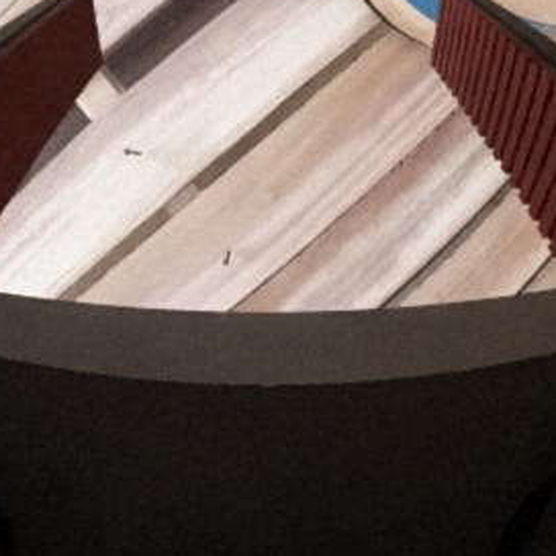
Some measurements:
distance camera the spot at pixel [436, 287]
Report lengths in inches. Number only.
12.2

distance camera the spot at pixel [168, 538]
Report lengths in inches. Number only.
0.8

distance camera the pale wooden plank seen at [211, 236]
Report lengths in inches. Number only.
10.9

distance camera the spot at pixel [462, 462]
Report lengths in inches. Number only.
0.9

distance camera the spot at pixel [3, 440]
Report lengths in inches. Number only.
0.9

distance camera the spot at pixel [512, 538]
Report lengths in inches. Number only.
0.9

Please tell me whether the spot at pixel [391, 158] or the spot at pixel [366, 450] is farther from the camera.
spot at pixel [391, 158]

